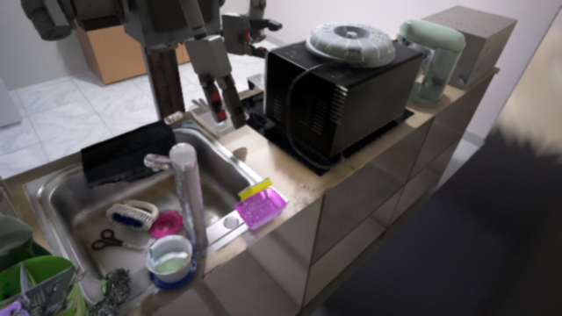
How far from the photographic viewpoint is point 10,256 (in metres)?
0.60

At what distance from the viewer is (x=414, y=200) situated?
2070 mm

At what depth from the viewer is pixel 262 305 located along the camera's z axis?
4.925 feet

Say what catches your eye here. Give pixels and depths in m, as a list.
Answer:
- grey lid (360, 52): 0.957 m
- chrome tap (191, 222): 0.704 m
- cup (169, 266): 0.724 m
- steel wool scrubber (113, 285): 0.665 m
- pink sponge holder (257, 204): 0.897 m
- black cloth (146, 138): 1.104 m

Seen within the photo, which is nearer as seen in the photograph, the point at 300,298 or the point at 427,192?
the point at 300,298

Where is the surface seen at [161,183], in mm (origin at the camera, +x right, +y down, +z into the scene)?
(-439, 92, 1168)

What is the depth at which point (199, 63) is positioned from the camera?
1.03 metres

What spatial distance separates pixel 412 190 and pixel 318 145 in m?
1.38

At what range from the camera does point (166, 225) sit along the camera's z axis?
41.34 inches

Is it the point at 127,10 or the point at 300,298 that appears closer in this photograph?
the point at 127,10

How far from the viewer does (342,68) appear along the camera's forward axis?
3.166 feet

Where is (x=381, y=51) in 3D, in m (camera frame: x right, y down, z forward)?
(0.308, -0.327, 0.976)

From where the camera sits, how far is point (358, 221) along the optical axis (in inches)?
56.34

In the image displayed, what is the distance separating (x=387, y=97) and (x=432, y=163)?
140.1 cm

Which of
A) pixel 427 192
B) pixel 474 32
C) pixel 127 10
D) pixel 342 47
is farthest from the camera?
pixel 427 192

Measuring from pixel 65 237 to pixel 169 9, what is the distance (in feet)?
2.62

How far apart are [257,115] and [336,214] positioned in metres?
0.58

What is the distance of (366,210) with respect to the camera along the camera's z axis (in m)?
1.49
